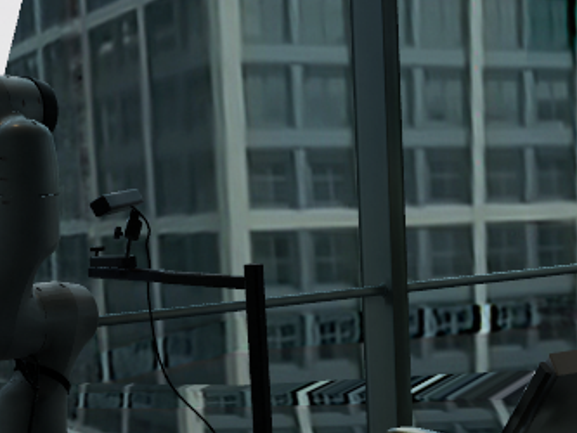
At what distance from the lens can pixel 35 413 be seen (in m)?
1.942

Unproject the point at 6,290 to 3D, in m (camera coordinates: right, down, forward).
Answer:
(-0.410, 0.107, 1.908)

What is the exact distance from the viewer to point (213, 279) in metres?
2.136

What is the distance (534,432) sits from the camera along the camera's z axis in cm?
344.2

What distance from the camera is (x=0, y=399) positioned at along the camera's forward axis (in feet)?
6.426

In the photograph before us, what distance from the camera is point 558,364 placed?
333.5cm

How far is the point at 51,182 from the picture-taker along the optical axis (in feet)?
6.384

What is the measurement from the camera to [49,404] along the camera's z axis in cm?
195.4

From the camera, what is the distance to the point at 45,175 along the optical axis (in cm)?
193.7

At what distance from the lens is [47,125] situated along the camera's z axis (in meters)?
2.043
